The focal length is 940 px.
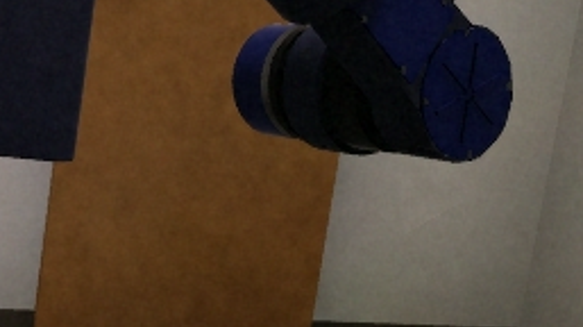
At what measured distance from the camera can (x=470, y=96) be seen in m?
0.46

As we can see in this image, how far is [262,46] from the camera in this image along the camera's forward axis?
0.53m

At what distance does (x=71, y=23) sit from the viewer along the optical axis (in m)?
0.27

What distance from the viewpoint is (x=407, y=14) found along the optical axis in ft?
1.38

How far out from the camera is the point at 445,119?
1.470ft

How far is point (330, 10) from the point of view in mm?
392
